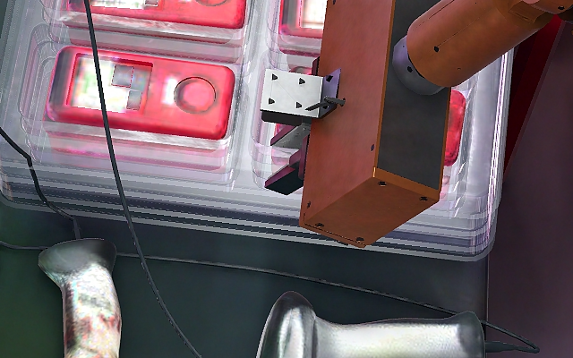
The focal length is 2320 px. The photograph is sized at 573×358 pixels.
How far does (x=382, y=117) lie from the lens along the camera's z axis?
4.174ft

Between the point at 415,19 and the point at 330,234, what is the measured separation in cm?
13.1

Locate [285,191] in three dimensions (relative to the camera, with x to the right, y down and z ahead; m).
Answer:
(-0.001, 0.007, 1.418)

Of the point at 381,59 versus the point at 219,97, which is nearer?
the point at 381,59

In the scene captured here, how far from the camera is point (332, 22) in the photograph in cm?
137.0

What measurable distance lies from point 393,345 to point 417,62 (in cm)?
22.3

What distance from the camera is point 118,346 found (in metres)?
1.425

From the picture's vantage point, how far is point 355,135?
1.290 metres

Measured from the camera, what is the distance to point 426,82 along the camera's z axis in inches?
50.39

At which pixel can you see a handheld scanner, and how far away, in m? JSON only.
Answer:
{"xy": [85, 298], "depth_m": 1.432}

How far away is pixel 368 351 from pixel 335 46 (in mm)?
192

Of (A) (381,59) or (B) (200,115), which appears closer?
(A) (381,59)

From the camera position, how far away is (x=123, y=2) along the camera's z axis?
4.858 feet

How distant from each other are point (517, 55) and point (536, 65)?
2.1cm

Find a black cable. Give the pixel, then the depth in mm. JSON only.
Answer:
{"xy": [171, 320], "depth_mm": 1357}

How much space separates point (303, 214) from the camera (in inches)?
51.96

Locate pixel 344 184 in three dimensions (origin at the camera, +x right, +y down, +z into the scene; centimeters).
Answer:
(3.2, 0.3, 128.3)

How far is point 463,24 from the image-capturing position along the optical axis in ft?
4.027

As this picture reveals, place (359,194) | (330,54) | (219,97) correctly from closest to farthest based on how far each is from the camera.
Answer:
(359,194) < (330,54) < (219,97)
